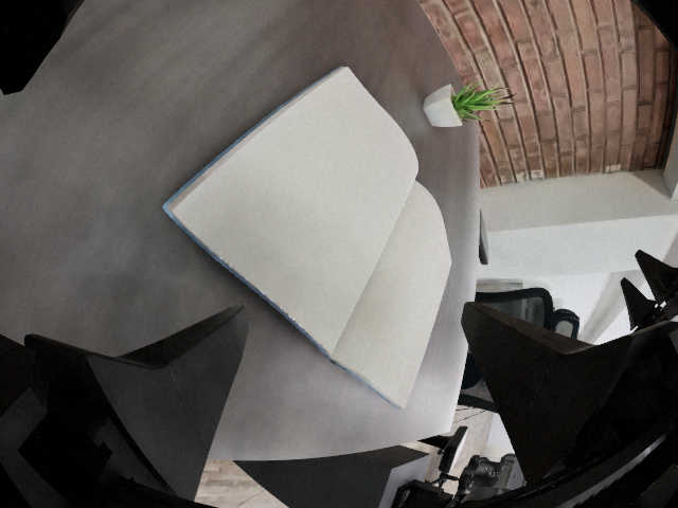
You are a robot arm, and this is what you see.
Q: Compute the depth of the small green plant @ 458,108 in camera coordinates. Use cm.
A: I'd say 36.4 cm.
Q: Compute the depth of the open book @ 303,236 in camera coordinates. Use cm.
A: I'd say 16.6 cm.
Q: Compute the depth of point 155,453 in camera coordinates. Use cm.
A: I'd say 4.5 cm.
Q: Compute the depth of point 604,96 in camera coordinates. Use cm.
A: I'd say 46.7 cm.
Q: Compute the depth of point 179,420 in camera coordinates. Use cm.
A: I'd say 5.6 cm.
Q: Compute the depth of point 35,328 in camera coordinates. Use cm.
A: I'd say 6.9 cm.
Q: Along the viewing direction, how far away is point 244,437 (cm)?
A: 14.4 cm.
